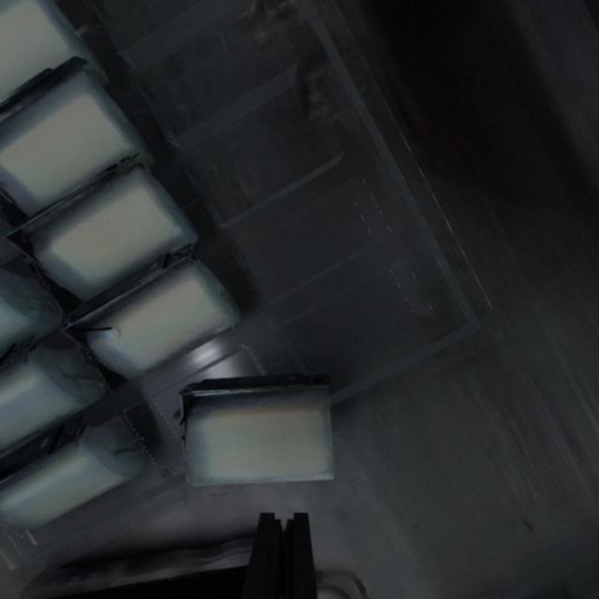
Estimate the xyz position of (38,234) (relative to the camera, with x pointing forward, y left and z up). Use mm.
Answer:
(134, 123, 31)

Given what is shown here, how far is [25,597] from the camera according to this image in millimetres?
169

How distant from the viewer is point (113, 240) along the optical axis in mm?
137

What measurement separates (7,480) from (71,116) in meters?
0.184

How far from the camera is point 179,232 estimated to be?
143mm

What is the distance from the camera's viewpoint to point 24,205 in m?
0.143

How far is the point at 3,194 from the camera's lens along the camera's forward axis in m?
0.140

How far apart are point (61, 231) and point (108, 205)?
26 millimetres

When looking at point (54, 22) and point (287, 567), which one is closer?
point (287, 567)

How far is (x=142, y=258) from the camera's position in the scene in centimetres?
14.6

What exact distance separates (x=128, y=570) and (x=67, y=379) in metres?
0.126

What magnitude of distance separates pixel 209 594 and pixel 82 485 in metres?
0.099

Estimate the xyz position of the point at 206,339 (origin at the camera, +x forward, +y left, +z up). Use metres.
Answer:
(0.154, 0.051, -0.022)

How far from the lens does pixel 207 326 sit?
145 millimetres

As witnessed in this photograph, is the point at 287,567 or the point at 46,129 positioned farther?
the point at 46,129

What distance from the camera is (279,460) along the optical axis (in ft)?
0.416
